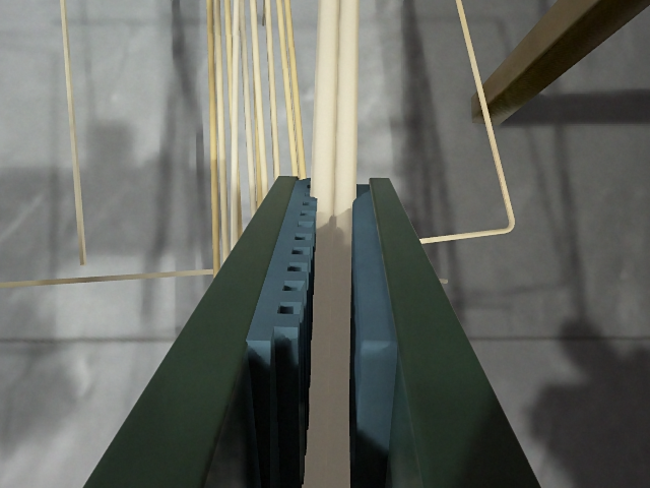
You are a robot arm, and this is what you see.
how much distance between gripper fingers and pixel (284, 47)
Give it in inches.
6.9
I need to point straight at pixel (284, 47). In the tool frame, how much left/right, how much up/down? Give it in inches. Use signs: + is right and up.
-1.1, 1.1
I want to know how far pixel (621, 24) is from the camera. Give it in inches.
12.6
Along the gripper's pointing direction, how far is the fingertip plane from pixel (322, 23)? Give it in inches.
0.4
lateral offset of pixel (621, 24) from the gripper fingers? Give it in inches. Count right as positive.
7.5
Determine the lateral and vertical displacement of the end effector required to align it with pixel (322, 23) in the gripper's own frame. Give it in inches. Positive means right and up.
-0.1, 1.4
